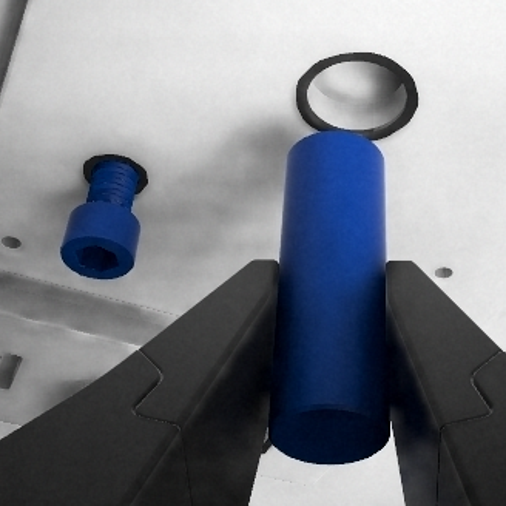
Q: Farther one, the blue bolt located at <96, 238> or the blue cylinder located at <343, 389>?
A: the blue bolt
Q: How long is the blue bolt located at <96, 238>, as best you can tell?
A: 0.022 m
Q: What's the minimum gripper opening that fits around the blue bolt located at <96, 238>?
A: 0.012 m
